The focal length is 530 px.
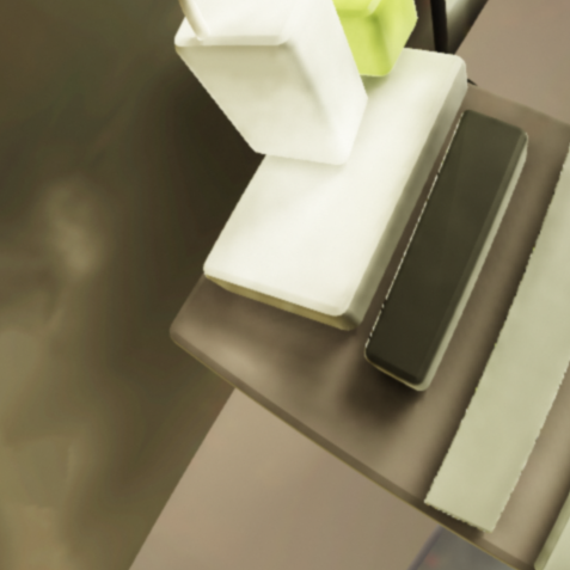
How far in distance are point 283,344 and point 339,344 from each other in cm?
2.5

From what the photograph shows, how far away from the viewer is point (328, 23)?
16.5cm

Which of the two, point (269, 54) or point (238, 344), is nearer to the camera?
point (269, 54)

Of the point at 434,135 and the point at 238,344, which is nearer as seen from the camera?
the point at 434,135

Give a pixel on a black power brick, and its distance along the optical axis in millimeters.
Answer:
(428,308), 187 millimeters

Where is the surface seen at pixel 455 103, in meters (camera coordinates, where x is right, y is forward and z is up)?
(0.076, 0.220, 0.083)

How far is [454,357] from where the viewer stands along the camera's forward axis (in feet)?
0.656

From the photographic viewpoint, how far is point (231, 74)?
17.2 centimetres

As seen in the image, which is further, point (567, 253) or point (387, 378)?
point (387, 378)

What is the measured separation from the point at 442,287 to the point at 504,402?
0.048 meters

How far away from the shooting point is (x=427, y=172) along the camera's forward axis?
21.9 centimetres

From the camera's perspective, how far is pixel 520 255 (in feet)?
0.663

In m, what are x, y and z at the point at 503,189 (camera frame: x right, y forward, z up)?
(0.084, 0.191, 0.038)

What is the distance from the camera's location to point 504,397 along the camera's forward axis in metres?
0.169

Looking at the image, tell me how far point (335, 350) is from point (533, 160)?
122 millimetres

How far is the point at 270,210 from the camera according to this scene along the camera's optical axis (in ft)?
0.723

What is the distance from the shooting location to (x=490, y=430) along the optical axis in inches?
6.61

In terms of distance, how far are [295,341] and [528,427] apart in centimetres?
10.4

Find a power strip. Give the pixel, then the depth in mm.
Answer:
[308, 244], 209 mm
